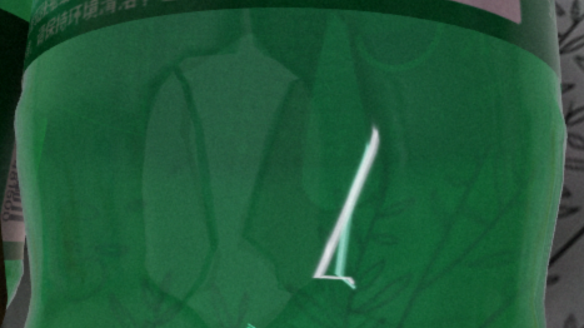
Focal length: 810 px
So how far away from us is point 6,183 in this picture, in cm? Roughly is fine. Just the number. 11
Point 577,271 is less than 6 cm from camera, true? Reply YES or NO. NO
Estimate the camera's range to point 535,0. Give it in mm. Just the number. 79
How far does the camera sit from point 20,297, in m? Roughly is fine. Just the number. 0.14
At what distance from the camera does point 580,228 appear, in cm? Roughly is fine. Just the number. 12
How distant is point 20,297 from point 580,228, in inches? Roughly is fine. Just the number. 4
